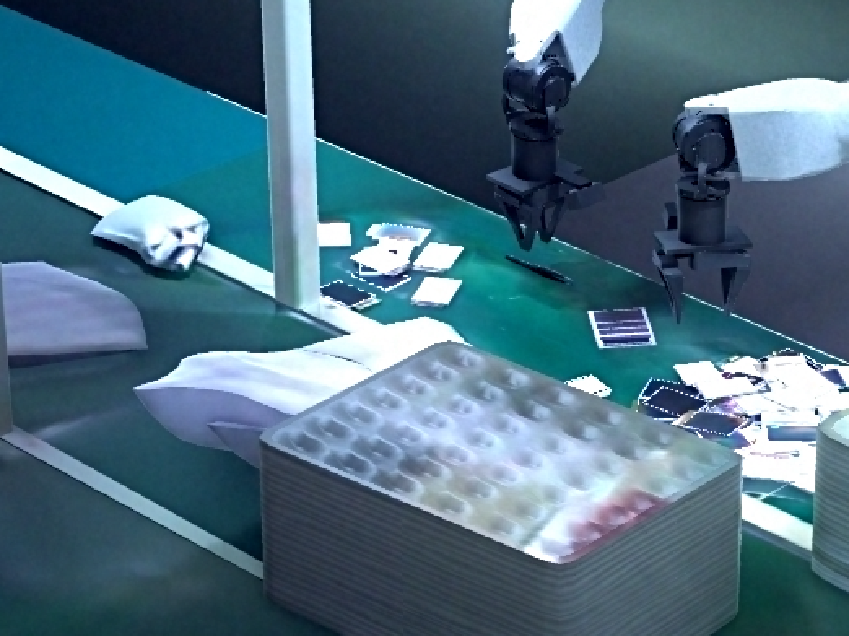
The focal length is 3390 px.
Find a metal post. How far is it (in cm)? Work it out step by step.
Pixel: (287, 225)
Edges: (261, 5), (308, 3)
Size in the image = √((308 - 261)² + (5 - 3)²) = 47 px
True size ≈ 5.5 cm
Depth = focal length × true size / size in the image = 3390 × 5.5 / 47 = 396.7 cm
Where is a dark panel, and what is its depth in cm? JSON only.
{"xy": [708, 423], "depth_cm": 382.0}
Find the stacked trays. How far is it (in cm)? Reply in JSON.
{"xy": [731, 500], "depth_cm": 341.7}
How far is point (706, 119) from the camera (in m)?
3.835
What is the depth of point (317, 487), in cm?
339.1
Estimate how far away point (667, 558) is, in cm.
335.1
